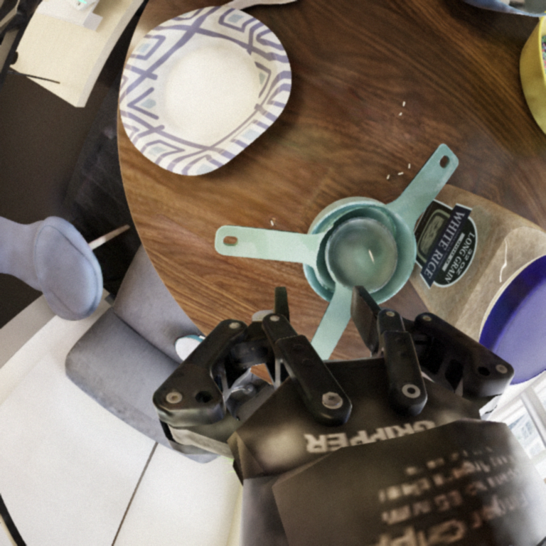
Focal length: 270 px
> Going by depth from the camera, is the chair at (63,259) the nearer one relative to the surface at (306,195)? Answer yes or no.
no
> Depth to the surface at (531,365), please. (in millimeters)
114 mm
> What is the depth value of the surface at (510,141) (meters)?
0.178 m
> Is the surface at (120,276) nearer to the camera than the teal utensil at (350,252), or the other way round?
the teal utensil at (350,252)
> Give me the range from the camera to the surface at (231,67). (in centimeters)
19.0 cm
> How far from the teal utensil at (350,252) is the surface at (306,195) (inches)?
2.6 in
